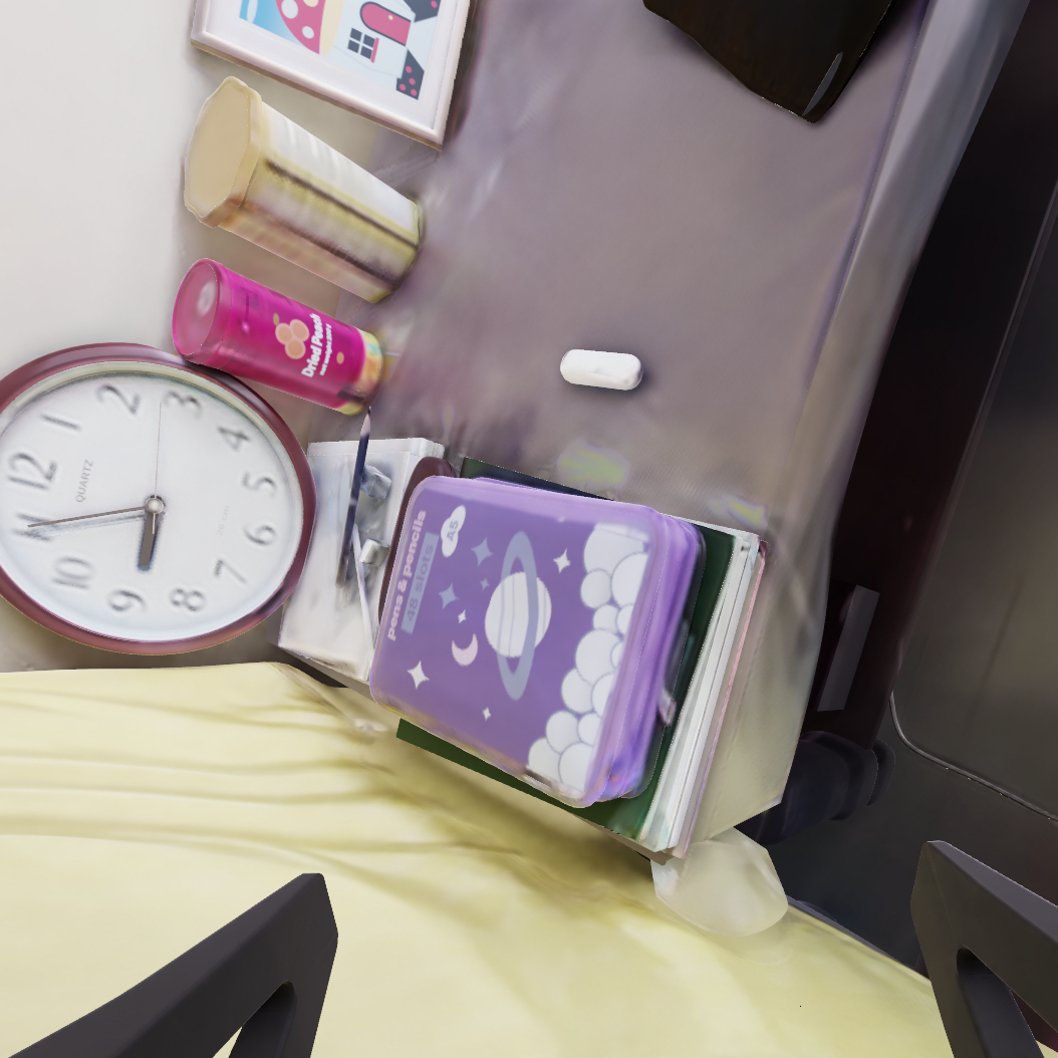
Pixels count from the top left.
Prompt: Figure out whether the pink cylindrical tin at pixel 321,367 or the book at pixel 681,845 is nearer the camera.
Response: the book

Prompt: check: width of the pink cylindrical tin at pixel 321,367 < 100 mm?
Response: yep

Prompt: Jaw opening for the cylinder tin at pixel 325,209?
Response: 99 mm

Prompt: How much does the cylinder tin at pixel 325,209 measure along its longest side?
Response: 147 mm

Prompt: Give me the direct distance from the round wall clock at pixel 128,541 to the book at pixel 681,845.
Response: 540 mm

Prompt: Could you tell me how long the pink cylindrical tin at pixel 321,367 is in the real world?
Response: 140 mm

